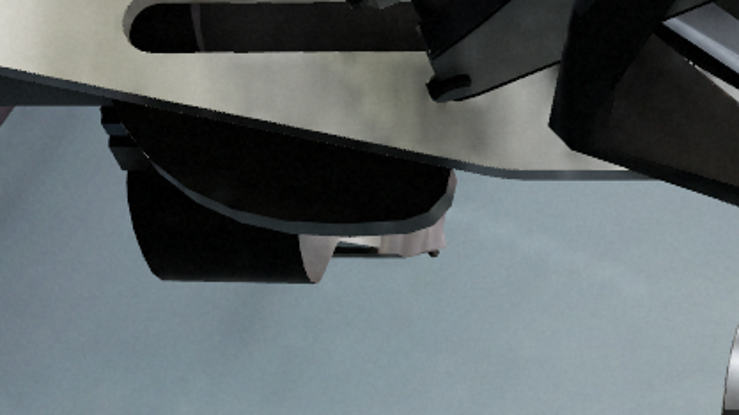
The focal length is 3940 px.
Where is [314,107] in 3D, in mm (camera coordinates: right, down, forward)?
(-5, -10, 388)

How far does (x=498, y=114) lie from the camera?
0.386 metres

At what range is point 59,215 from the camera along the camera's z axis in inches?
27.29

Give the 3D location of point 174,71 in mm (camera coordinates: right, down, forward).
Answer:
(-19, -13, 391)

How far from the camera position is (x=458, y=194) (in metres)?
0.682

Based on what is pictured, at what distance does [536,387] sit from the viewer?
0.638 metres

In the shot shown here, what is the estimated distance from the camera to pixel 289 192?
39.4 centimetres

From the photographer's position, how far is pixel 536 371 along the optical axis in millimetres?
641

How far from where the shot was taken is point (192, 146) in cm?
39.7

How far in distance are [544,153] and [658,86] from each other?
103mm

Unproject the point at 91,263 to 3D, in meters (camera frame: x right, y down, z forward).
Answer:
(-0.048, 0.010, 0.681)

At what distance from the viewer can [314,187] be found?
1.293 feet

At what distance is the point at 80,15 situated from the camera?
393 mm
